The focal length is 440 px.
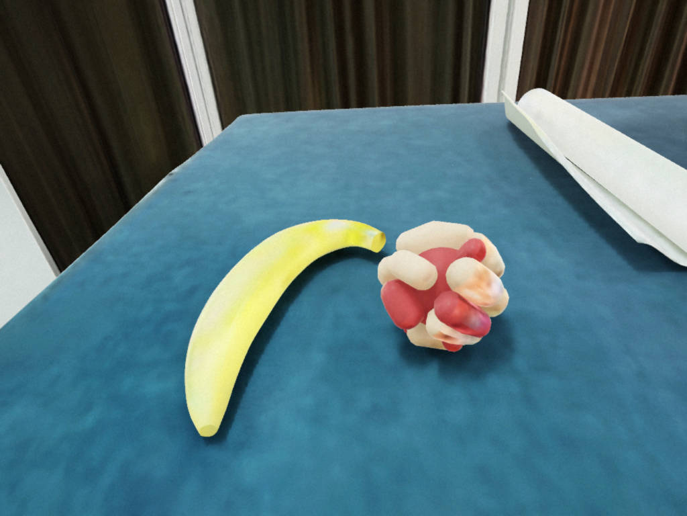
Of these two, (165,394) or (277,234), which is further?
(277,234)

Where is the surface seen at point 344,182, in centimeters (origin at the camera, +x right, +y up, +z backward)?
(0.1, 7.5, -44.3)

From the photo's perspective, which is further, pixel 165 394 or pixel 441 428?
pixel 165 394

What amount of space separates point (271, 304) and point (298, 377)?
51 millimetres

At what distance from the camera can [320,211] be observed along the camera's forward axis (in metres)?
0.396

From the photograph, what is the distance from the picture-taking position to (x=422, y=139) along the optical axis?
526mm

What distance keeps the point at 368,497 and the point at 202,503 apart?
70 millimetres

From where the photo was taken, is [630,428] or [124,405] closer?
[630,428]

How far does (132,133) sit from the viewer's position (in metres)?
0.878

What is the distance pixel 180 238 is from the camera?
14.77 inches

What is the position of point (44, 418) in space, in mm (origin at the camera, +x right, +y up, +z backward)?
(-156, -83, -231)

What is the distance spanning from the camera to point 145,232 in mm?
390

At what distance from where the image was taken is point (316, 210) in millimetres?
398

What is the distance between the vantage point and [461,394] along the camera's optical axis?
223 mm

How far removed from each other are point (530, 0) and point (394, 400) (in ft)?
2.385

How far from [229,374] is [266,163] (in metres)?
0.324

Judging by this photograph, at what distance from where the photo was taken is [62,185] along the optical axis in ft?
3.162
